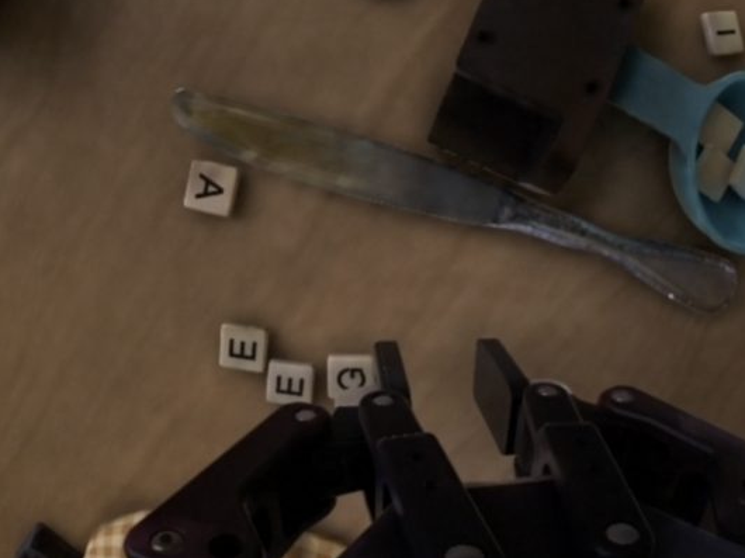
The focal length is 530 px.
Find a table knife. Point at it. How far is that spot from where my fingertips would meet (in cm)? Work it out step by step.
Where the fingertips would meet: pixel (435, 366), depth: about 17.1 cm
Table knife: pixel (423, 184), depth: about 19.2 cm
Forward = object depth - fingertip depth = 19.2 - 17.1 = 2.1 cm
Right of the fingertips: about -0.2 cm
Down from the fingertips: about -6.3 cm
Distance = sqrt(forward^2 + right^2 + down^2) = sqrt(2.1^2 + (-0.2)^2 + (-6.3)^2) = 6.6 cm
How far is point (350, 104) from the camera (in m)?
0.19
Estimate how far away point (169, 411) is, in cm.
22.0
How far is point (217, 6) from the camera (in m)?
0.18
